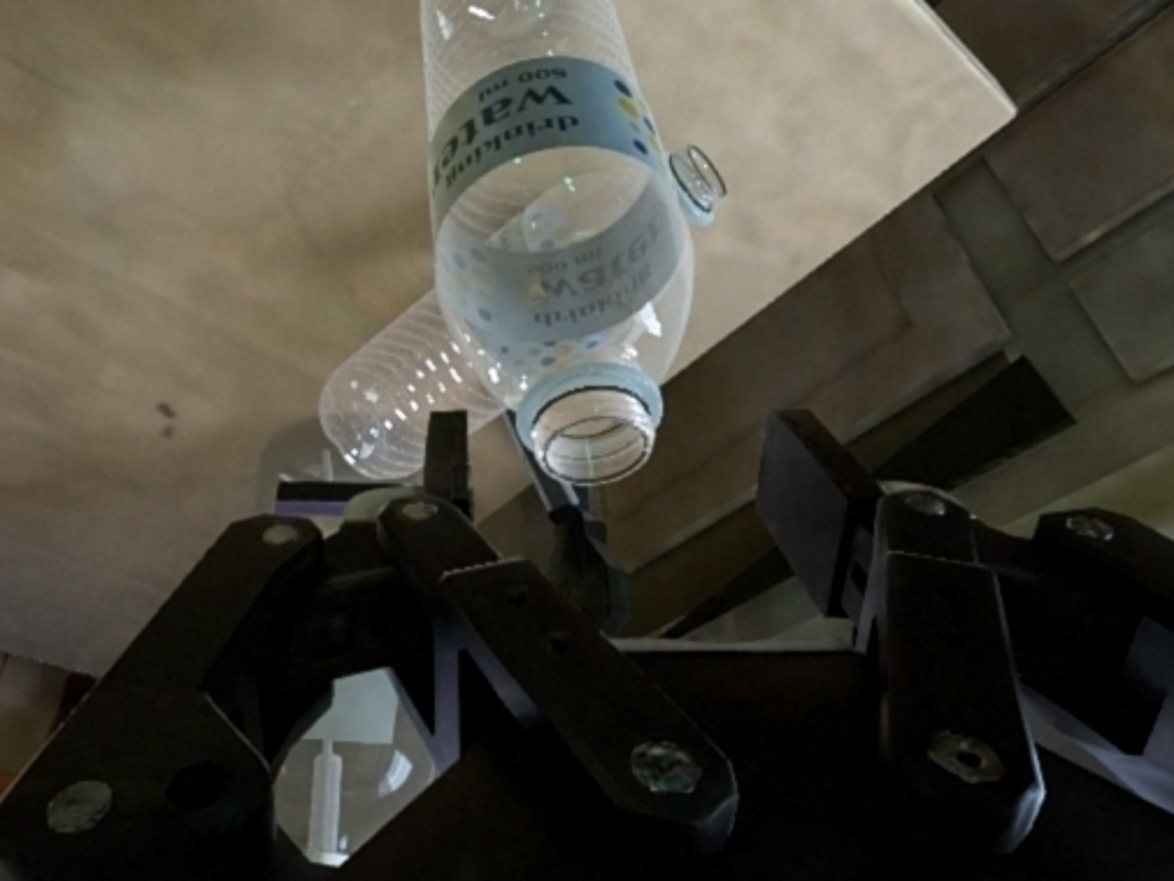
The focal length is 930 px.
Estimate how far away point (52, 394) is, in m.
0.459
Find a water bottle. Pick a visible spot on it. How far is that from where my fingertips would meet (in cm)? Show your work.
Where the fingertips would meet: at (612, 452), depth ≈ 17.7 cm
Water bottle: at (580, 331), depth ≈ 19.3 cm
Forward = object depth - fingertip depth = 19.3 - 17.7 = 1.6 cm
Right of the fingertips ≈ -0.4 cm
Down from the fingertips ≈ -2.5 cm
Distance = √(forward² + right² + down²) = √(1.6² + (-0.4)² + (-2.5)²) = 3.0 cm
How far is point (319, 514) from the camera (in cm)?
42.3
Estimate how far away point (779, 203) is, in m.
0.379
